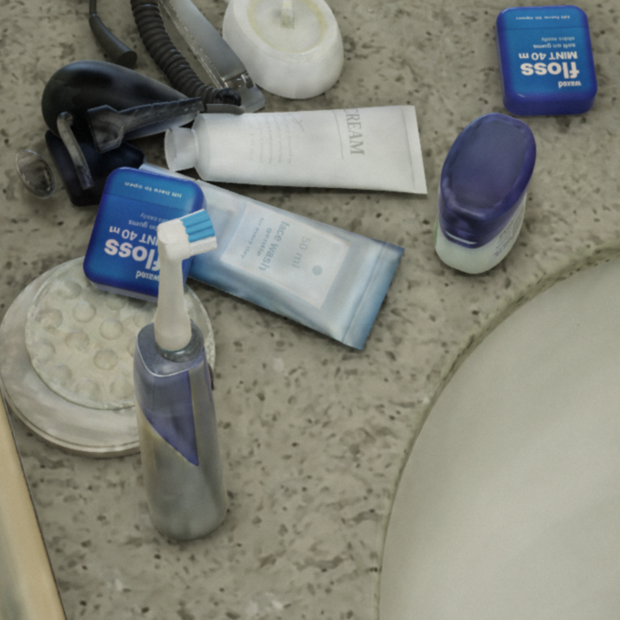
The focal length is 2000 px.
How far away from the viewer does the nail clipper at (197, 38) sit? Approximately 90.7 cm.
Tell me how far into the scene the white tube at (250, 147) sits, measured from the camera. Its depth is about 85.9 cm.
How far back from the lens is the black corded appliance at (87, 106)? It's roughly 85.7 cm from the lens.
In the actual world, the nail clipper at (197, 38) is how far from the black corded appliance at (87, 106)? approx 7.6 cm
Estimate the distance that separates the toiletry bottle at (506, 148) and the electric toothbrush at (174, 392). Just about 21.4 cm.
